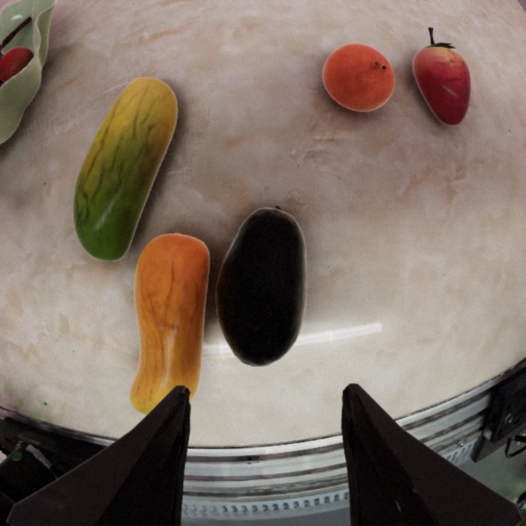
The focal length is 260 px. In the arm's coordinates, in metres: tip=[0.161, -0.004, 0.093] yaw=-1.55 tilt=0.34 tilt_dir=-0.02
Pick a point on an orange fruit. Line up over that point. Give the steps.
Orange fruit: pixel (356, 71)
Going straight down, the gripper lands at: (264, 356)
Gap right in the picture ~ 0.054 m
Gap up in the picture ~ 0.166 m
Picture right, in the arm's axes = (cos(yaw), sin(yaw)) = (cos(-1.55), sin(-1.55)) = (0.021, -1.000)
Picture up, in the arm's axes = (-sin(yaw), cos(yaw)) = (1.000, 0.021)
Move = gap right * picture right + gap up * picture up = 0.054 * (0.021, -1.000) + 0.166 * (1.000, 0.021) = (0.167, -0.051) m
Target = tip + move = (0.161, -0.004) + (0.167, -0.051) = (0.328, -0.055) m
Length of the move = sqrt(0.167**2 + (-0.051)**2) = 0.175 m
Already lined up (within 0.02 m)? 0.175 >= 0.02, so no
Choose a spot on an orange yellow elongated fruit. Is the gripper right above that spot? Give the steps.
Orange yellow elongated fruit: pixel (183, 288)
Going straight down, the gripper lands at: (264, 356)
Gap right in the picture ~ -0.041 m
Gap up in the picture ~ 0.036 m
Picture right, in the arm's axes = (cos(yaw), sin(yaw)) = (cos(-1.55), sin(-1.55)) = (0.021, -1.000)
Picture up, in the arm's axes = (-sin(yaw), cos(yaw)) = (1.000, 0.021)
Move = gap right * picture right + gap up * picture up = -0.041 * (0.021, -1.000) + 0.036 * (1.000, 0.021) = (0.035, 0.042) m
Target = tip + move = (0.161, -0.004) + (0.035, 0.042) = (0.196, 0.038) m
Length of the move = sqrt(0.035**2 + 0.042**2) = 0.055 m
Lined up (within 0.02 m)? 0.055 >= 0.02, so no
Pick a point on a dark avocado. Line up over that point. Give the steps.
Dark avocado: pixel (259, 334)
Going straight down, the gripper lands at: (264, 356)
Gap right in the picture ~ -0.003 m
Gap up in the picture ~ 0.015 m
Picture right, in the arm's axes = (cos(yaw), sin(yaw)) = (cos(-1.55), sin(-1.55)) = (0.021, -1.000)
Picture up, in the arm's axes = (-sin(yaw), cos(yaw)) = (1.000, 0.021)
Move = gap right * picture right + gap up * picture up = -0.003 * (0.021, -1.000) + 0.015 * (1.000, 0.021) = (0.015, 0.003) m
Target = tip + move = (0.161, -0.004) + (0.015, 0.003) = (0.176, -0.001) m
Length of the move = sqrt(0.015**2 + 0.003**2) = 0.015 m
Already lined up (within 0.02 m)? 0.015 < 0.02, so yes
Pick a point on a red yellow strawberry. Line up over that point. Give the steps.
Red yellow strawberry: pixel (441, 75)
Going straight down, the gripper lands at: (264, 356)
Gap right in the picture ~ 0.130 m
Gap up in the picture ~ 0.187 m
Picture right, in the arm's axes = (cos(yaw), sin(yaw)) = (cos(-1.55), sin(-1.55)) = (0.021, -1.000)
Picture up, in the arm's axes = (-sin(yaw), cos(yaw)) = (1.000, 0.021)
Move = gap right * picture right + gap up * picture up = 0.130 * (0.021, -1.000) + 0.187 * (1.000, 0.021) = (0.190, -0.126) m
Target = tip + move = (0.161, -0.004) + (0.190, -0.126) = (0.351, -0.130) m
Length of the move = sqrt(0.190**2 + (-0.126)**2) = 0.228 m
Already lined up (within 0.02 m)? 0.228 >= 0.02, so no
